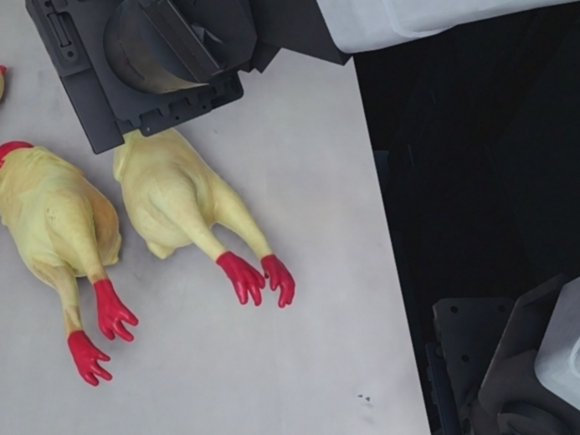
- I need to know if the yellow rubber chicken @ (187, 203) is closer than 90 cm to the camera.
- Yes
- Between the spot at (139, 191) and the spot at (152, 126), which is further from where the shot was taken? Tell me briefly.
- The spot at (139, 191), I'd say.
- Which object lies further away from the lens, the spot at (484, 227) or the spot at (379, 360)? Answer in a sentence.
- The spot at (484, 227) lies farther out.
